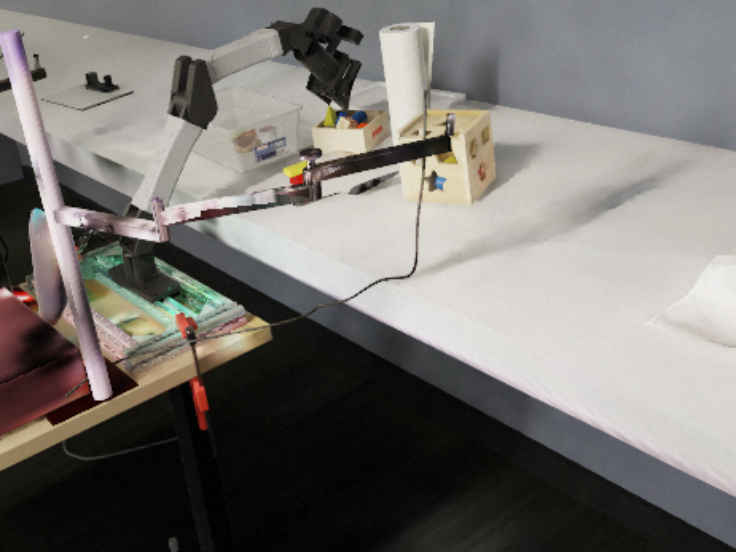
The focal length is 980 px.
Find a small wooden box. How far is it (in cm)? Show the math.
Location: (344, 145)
Endpoints: (313, 142), (388, 126)
Apparent span = sqrt((388 - 313)**2 + (142 - 126)**2) = 77 px
Real span ~ 18.1 cm
Depth = focal length * real span / apparent span = 980 * 18.1 / 77 = 230.4 cm
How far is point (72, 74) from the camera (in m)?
3.50
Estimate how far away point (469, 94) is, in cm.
244.7
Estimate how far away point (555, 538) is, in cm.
247.2
